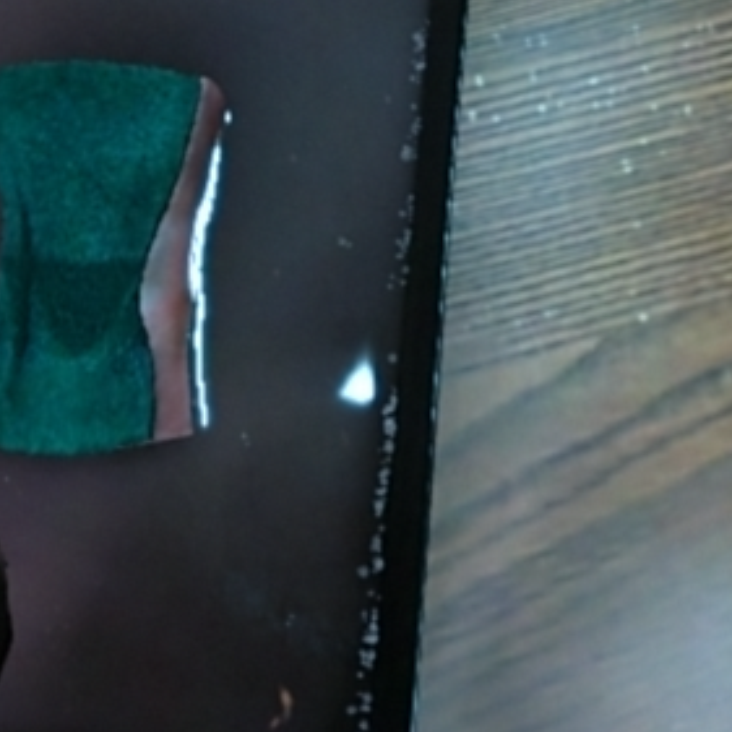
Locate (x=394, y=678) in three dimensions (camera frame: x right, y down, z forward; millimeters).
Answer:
(6, 62, 162)

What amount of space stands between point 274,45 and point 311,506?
0.122 metres

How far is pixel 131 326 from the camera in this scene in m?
0.165

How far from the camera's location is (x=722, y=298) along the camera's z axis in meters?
0.186

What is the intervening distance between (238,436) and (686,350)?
120 mm

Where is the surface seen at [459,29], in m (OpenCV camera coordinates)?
(0.021, -0.076, 0.142)

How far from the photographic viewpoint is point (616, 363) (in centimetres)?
18.8

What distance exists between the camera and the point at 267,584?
0.185 meters

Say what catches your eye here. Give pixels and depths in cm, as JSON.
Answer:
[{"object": "green sponge", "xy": [141, 165], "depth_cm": 15.9}]

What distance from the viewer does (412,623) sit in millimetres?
150

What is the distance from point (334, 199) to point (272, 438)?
0.064 m

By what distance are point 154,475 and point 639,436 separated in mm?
125

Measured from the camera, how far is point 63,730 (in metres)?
0.188

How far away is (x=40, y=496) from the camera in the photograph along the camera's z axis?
0.186 metres

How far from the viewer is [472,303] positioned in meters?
0.188
